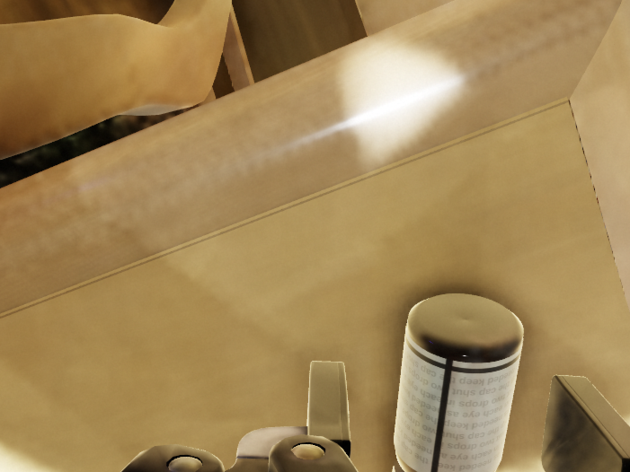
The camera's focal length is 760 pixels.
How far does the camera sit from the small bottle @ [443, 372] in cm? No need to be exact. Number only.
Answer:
16
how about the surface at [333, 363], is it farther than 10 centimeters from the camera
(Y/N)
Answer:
Y.
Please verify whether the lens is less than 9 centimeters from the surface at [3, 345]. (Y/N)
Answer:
N.
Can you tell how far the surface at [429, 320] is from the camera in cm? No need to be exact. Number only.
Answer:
17
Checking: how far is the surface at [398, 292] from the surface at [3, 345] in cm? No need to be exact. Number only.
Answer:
10
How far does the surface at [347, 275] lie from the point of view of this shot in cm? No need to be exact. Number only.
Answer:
18
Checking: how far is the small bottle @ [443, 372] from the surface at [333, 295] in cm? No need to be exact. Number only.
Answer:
3
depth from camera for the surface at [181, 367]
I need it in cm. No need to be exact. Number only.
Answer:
19
